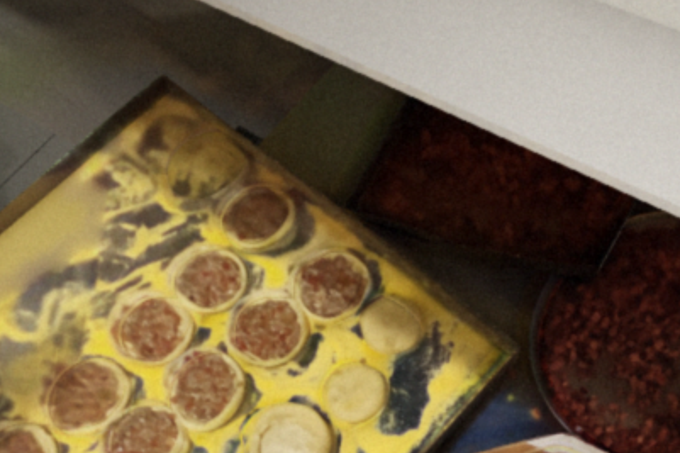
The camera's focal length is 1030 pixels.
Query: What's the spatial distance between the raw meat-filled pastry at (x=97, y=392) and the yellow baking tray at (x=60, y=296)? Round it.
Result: Estimated: 0.2 metres.
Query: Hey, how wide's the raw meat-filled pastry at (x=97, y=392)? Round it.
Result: I'd put it at 0.1 metres.
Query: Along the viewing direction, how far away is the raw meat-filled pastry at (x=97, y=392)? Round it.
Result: I'd estimate 1.3 metres.
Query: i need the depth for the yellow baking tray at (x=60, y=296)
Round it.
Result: The camera is 1.4 metres from the yellow baking tray at (x=60, y=296).
